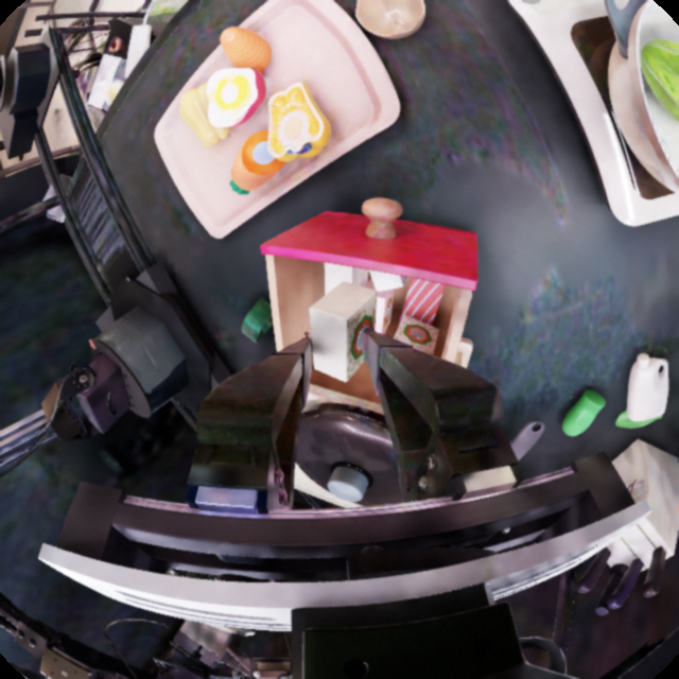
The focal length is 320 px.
Tell me the along-axis distance from the gripper's tips to the small orange food located at (251, 55).
a) 2.9 in b) 1.6 in c) 5.4 in
c)
Give me the side offset to the small orange food located at (251, 55), measured from the fingertips.
a) left 2.2 in b) right 2.2 in
a)
Looking at the image, how far left or right of the fingertips is the toy food located at (232, 108)?
a) right 2.8 in b) left 2.8 in
b)
how far is the orange yellow toy food located at (292, 119) off the gripper centerline, left or right?
a) left 1.0 in b) right 1.0 in
a)
Forward gap along the approach axis between gripper tips and the orange yellow toy food located at (292, 119)?
a) 1.3 in b) 2.5 in c) 4.7 in
c)
